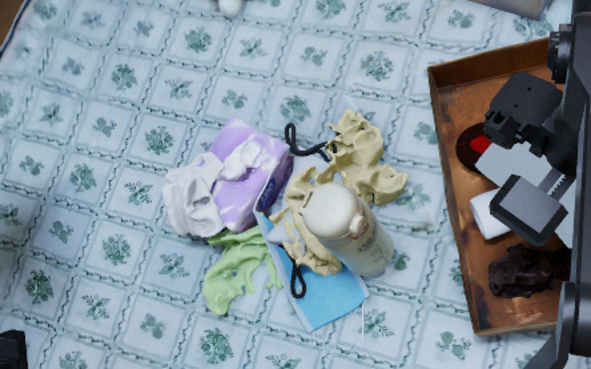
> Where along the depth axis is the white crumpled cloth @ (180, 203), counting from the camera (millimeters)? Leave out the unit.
758
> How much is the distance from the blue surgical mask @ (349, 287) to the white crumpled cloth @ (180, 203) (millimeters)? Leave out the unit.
240
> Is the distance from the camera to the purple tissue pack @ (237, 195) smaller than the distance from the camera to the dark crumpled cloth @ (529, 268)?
no
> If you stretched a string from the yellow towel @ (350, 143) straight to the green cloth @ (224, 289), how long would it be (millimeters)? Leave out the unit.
259
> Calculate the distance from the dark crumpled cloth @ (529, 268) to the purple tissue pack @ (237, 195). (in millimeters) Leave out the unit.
371
